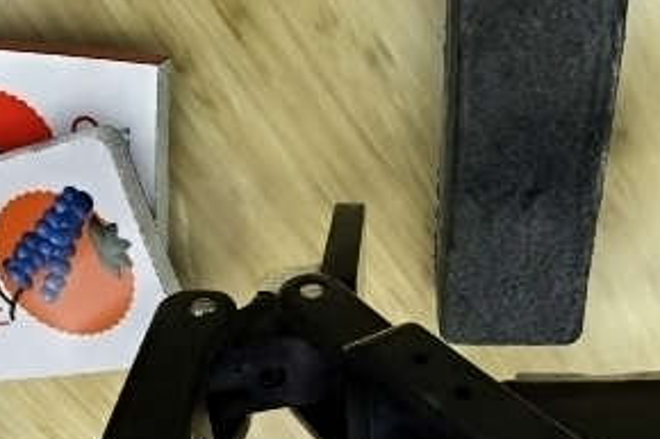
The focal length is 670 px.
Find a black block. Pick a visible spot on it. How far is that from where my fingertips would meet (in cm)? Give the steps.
Where the fingertips would meet: at (528, 223), depth ≈ 17.0 cm
Black block: at (522, 271), depth ≈ 20.8 cm
Ahead = object depth − fingertip depth = 20.8 − 17.0 = 3.8 cm
Right of the fingertips ≈ 0.5 cm
Down from the fingertips ≈ 1.6 cm
Straight-line distance = √(ahead² + right² + down²) = √(3.8² + 0.5² + 1.6²) = 4.2 cm
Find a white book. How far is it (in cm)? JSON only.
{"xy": [55, 244], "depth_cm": 20.9}
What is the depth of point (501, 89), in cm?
18.2
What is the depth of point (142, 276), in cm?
21.4
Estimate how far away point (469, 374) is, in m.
0.088
